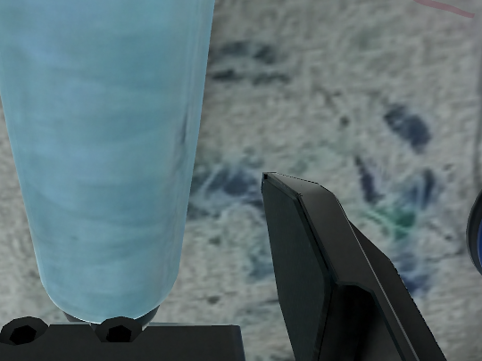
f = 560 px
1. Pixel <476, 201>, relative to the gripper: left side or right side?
right
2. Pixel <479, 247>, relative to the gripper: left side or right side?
right
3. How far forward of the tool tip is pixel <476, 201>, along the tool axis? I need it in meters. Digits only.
0.021
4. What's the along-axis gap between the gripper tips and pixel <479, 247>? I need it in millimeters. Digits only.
12
